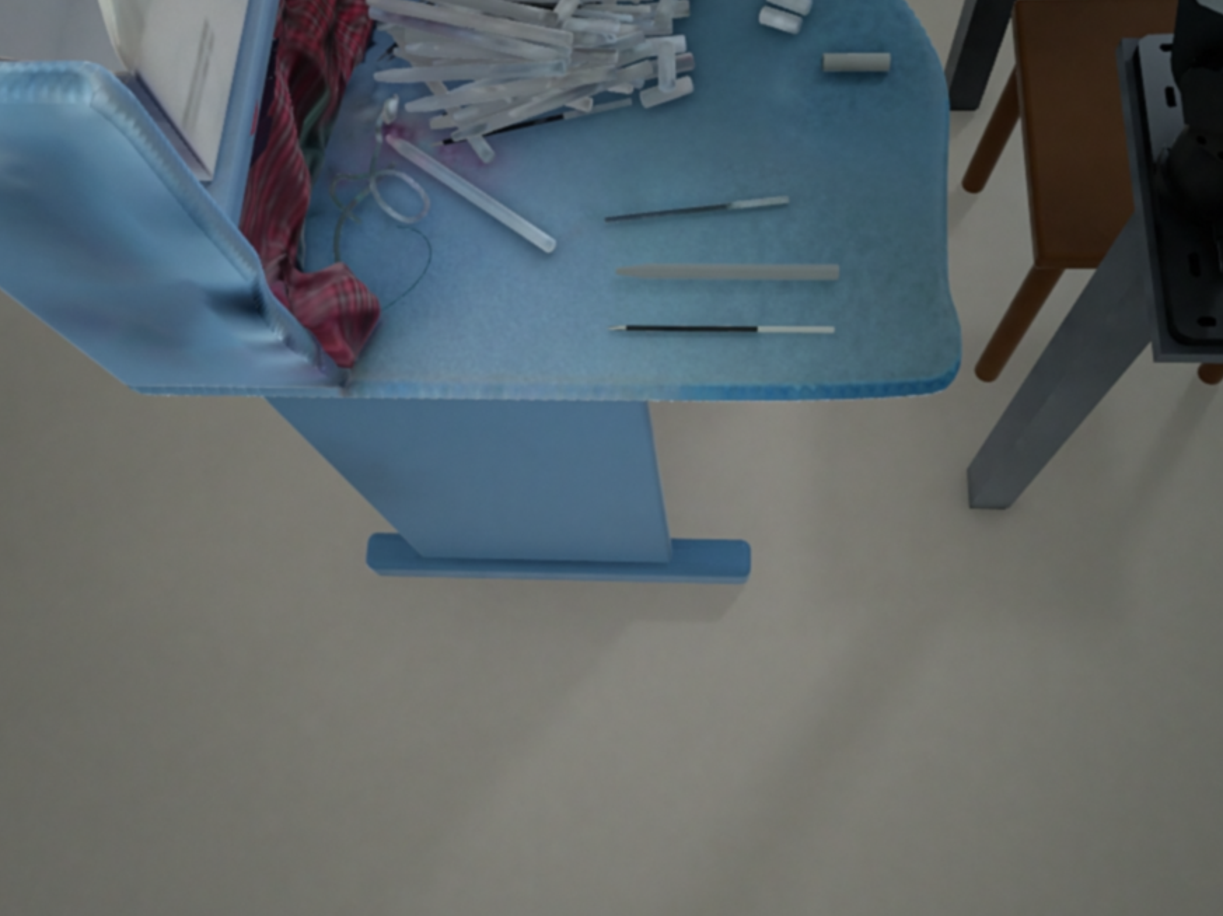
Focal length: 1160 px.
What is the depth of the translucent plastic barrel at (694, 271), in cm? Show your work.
Actual size ≈ 12.8 cm
Endpoints: (616, 270), (839, 273)
Size in pixels = √((839 − 616)² + (273 − 270)²) = 223 px
Depth = focal length × actual size ÷ size in pixels = 1160 × 12.8 ÷ 223 = 66.6 cm
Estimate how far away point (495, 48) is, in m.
0.689
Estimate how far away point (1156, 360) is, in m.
0.641
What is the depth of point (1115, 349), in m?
0.831
